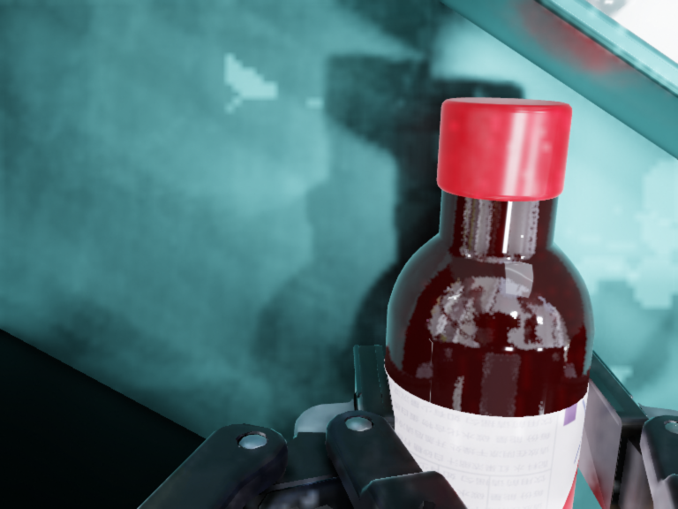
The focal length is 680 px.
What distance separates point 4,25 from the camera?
6.05 inches

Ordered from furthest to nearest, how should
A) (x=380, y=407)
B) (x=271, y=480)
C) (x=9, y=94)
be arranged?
(x=9, y=94) > (x=380, y=407) > (x=271, y=480)

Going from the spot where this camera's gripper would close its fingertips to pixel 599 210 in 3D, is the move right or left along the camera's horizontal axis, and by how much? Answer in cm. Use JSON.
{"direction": "right", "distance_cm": 3.0}

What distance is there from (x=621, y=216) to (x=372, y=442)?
88mm

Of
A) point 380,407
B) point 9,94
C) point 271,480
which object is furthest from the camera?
point 9,94

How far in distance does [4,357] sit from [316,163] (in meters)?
0.089

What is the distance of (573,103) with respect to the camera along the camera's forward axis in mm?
157

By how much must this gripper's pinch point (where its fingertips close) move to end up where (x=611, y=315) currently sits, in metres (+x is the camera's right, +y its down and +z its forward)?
(0.036, -0.016, 0.001)

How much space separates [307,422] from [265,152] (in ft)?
0.210

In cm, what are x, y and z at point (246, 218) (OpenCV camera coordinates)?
(-2.2, -0.9, 16.5)

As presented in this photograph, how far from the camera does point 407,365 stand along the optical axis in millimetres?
138

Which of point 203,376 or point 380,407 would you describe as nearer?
point 380,407

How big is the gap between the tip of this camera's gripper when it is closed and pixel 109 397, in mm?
91

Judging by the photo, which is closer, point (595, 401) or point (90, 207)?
point (595, 401)

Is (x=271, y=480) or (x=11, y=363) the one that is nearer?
(x=271, y=480)

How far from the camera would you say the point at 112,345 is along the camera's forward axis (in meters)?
0.175

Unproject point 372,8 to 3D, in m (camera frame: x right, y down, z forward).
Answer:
(0.008, -0.054, 0.152)

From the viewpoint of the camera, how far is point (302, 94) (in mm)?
157

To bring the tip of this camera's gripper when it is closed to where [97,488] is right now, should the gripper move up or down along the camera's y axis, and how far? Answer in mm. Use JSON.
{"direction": "down", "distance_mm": 18}

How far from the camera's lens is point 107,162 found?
0.162 metres

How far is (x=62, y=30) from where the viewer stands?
154 mm

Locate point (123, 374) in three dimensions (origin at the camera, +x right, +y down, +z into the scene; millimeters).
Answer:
(-56, 31, 177)

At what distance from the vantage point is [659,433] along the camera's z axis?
0.119 meters

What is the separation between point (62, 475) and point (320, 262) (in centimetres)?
7.4

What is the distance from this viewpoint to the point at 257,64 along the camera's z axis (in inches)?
6.11

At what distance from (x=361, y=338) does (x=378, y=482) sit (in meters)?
0.076
